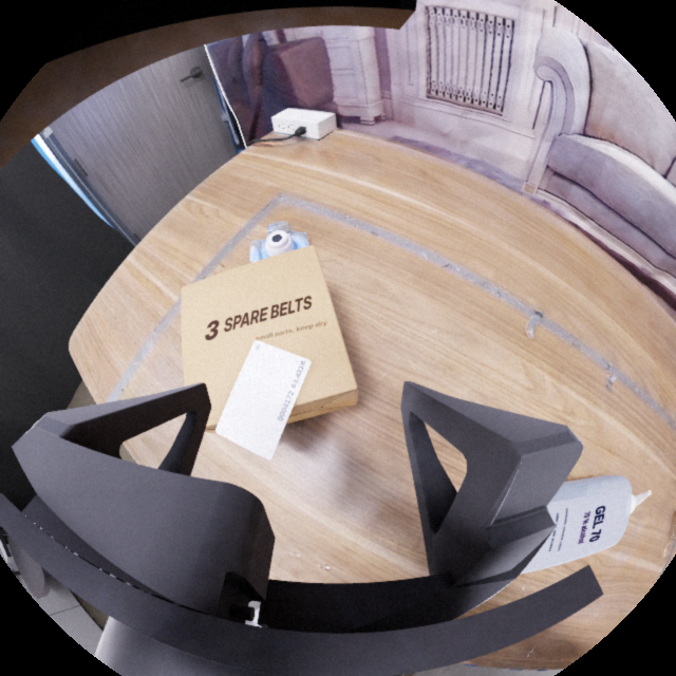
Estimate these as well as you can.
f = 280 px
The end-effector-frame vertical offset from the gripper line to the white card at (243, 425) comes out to 7.4 centimeters down.
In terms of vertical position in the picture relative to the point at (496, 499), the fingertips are further up.
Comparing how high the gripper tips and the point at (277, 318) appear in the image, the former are lower.
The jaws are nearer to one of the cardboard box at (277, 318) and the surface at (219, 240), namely the cardboard box at (277, 318).
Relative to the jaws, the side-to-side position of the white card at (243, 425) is 6.0 centimeters to the left.
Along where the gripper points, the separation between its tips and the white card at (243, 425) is 6.6 centimeters.
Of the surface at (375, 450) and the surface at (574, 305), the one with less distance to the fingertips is the surface at (375, 450).
